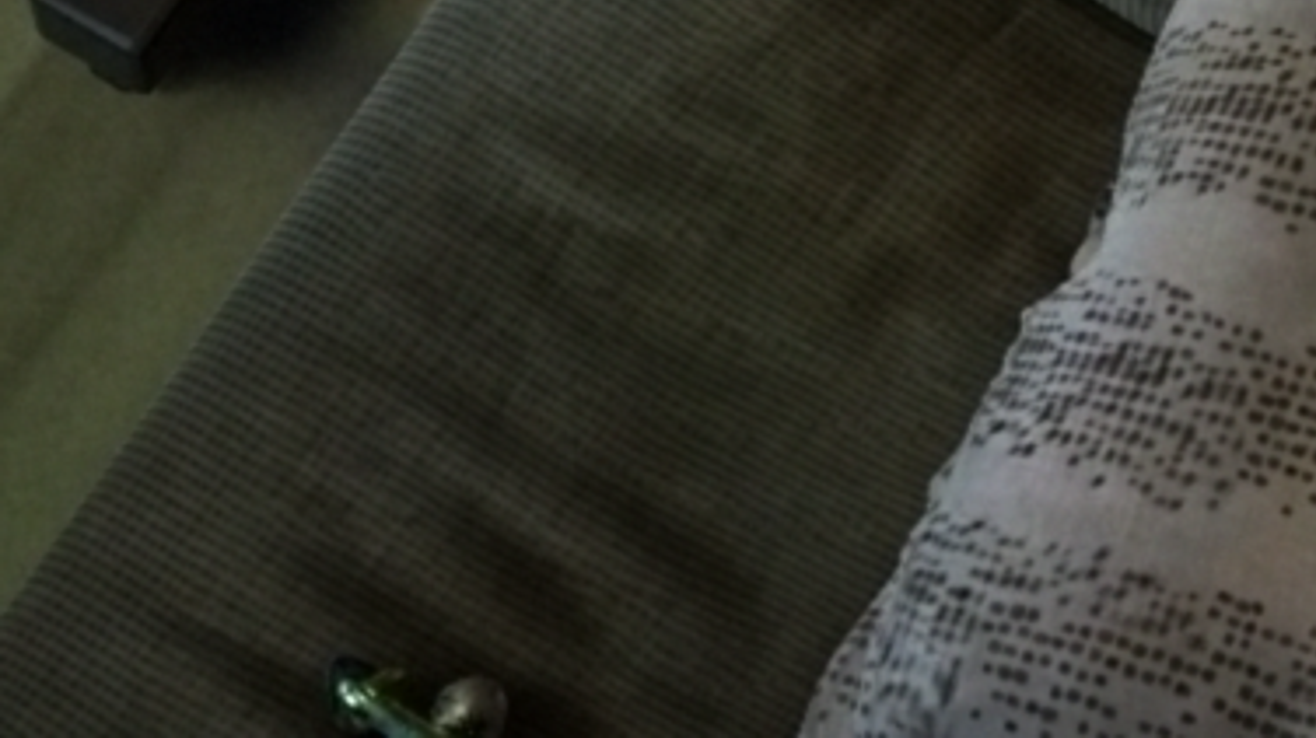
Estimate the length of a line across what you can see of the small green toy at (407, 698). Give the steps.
Real span ≈ 7.3 cm
Edge pixels: (329, 692), (507, 707)
Span in the image = √((507 - 329)² + (707 - 692)²) = 179 px
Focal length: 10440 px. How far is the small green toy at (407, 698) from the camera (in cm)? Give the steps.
Depth = focal length × real span / span in the image = 10440 × 7.3 / 179 = 425.8 cm
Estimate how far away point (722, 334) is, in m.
4.385
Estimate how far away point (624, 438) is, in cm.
436.0
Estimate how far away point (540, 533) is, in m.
4.339
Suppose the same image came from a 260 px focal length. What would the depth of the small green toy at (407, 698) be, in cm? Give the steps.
Depth = focal length × real span / span in the image = 260 × 7.3 / 179 = 10.6 cm
